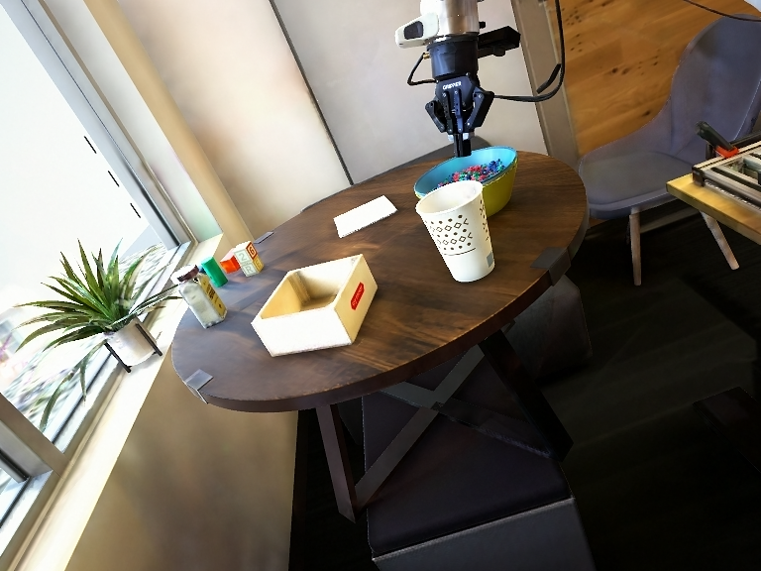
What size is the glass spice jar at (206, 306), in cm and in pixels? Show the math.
Real size ≈ 9.3 cm
Edge pixels: (188, 279), (218, 323)
Size in the image = sqrt((218 - 188)^2 + (323 - 279)^2) = 53 px
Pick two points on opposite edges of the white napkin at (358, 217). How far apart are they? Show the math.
Real size ≈ 12.3 cm
Edge pixels: (337, 228), (391, 203)
Size in the image = sqrt((391 - 337)^2 + (228 - 203)^2) = 60 px
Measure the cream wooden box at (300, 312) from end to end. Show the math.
Real size ≈ 17.8 cm
Edge pixels: (251, 324), (374, 295)
Size in the image = sqrt((374 - 251)^2 + (324 - 295)^2) = 126 px
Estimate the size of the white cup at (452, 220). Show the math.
Real size ≈ 13.3 cm
Edge pixels: (447, 184), (462, 281)
Size in the image = sqrt((462 - 447)^2 + (281 - 184)^2) = 98 px
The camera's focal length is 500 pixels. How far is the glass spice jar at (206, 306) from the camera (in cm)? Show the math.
Depth = focal length * real size / size in the image = 500 * 9.3 / 53 = 87.7 cm
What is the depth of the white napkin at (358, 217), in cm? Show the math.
Depth = focal length * real size / size in the image = 500 * 12.3 / 60 = 102.5 cm
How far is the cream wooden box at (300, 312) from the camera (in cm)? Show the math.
Depth = focal length * real size / size in the image = 500 * 17.8 / 126 = 70.6 cm
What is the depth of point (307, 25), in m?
2.080
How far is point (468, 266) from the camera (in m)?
0.649
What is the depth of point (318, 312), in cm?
63.0
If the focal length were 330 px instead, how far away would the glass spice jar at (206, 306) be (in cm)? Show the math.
Depth = focal length * real size / size in the image = 330 * 9.3 / 53 = 57.9 cm
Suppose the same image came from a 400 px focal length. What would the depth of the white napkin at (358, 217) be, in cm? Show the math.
Depth = focal length * real size / size in the image = 400 * 12.3 / 60 = 82.0 cm
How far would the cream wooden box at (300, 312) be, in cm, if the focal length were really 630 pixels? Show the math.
Depth = focal length * real size / size in the image = 630 * 17.8 / 126 = 89.0 cm
